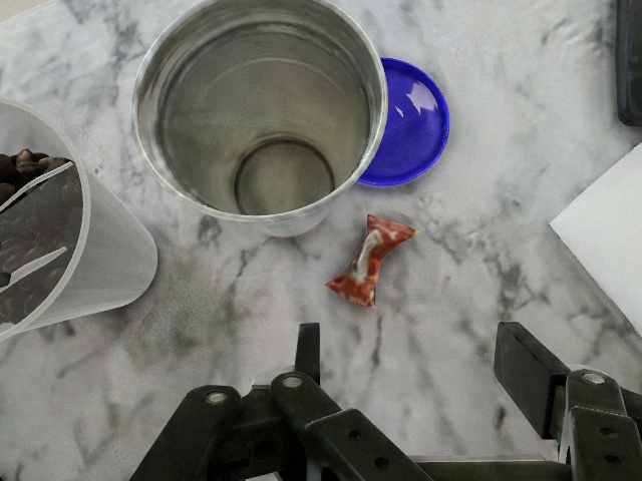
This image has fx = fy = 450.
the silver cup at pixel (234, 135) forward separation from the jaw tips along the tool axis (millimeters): 119
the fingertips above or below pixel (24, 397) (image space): above
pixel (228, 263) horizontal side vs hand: left
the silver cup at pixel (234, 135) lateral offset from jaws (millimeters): left 80
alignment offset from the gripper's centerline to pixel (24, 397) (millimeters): left 208, down 79
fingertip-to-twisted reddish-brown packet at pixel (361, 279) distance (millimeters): 99
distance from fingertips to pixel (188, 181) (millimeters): 114
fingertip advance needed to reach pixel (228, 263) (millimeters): 121
